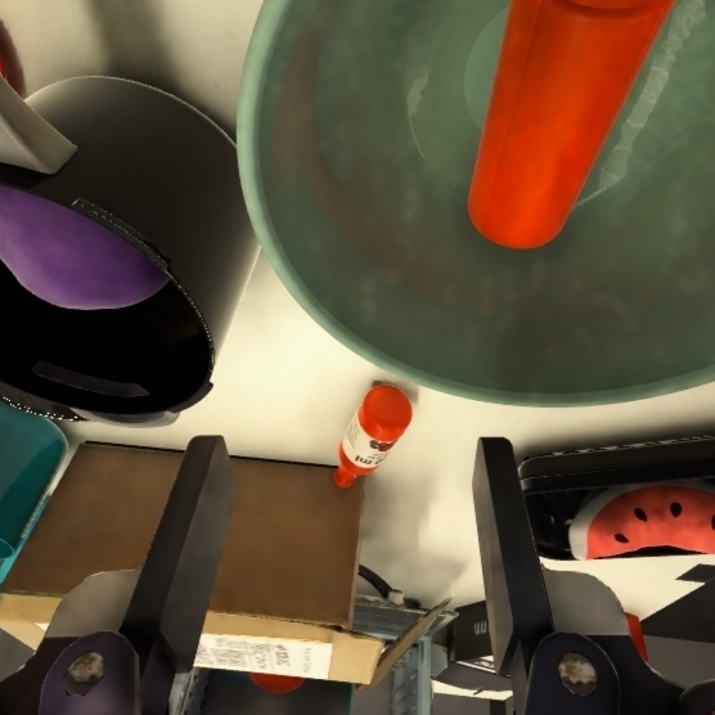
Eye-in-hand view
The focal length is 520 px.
the red bottle seen at (606, 19) left or right of hand	Right
hand lateral shift for the spot at pixel (131, 57)	3 inches left
the red bottle seen at (606, 19) along-axis offset from the gripper tips	2 inches
